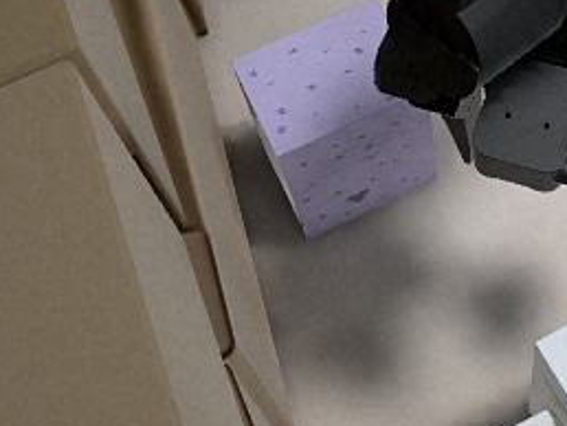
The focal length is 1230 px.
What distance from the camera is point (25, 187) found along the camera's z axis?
1.642ft

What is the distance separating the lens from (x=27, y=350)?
0.47m

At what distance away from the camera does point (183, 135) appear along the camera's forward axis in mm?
732

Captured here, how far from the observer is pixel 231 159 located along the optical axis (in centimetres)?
97.9

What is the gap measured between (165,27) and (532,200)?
0.31 meters

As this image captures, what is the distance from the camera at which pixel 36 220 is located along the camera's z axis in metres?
0.49

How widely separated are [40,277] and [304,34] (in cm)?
40.4

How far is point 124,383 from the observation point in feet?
1.51

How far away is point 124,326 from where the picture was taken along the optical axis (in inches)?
18.51

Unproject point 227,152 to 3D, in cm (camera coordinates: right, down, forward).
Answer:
(-4.4, -4.8, 98.2)

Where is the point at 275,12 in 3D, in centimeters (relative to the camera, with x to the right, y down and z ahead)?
(-0.6, -16.8, 102.7)

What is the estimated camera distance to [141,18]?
2.517ft

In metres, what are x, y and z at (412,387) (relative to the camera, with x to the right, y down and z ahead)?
(0.093, 0.126, 0.882)

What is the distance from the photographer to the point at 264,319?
89.4 cm
